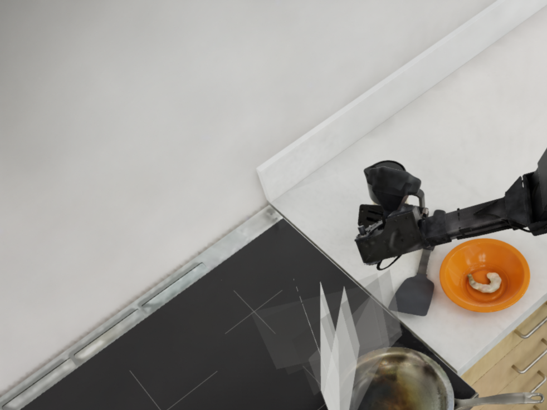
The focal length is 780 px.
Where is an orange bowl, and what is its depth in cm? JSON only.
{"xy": [461, 263], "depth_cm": 154.5}
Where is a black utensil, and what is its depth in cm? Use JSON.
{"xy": [413, 293], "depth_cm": 152.1}
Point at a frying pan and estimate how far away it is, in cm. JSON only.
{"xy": [406, 409], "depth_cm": 139.6}
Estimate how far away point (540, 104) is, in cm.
179.4
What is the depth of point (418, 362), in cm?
142.0
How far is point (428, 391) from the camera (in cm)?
140.8
